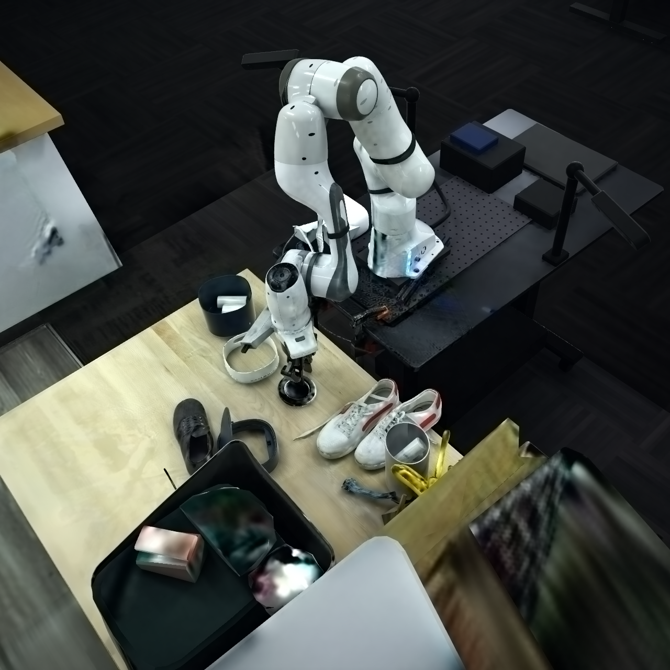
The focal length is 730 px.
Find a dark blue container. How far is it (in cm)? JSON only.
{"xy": [209, 290], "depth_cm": 194.0}
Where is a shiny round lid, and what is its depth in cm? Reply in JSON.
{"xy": [302, 392], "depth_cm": 177.3}
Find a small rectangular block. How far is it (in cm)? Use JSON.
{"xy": [172, 540], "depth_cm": 118.6}
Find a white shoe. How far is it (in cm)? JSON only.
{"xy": [330, 446], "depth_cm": 163.1}
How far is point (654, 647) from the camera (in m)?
1.033
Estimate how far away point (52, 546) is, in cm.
155.6
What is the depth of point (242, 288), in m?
1.952
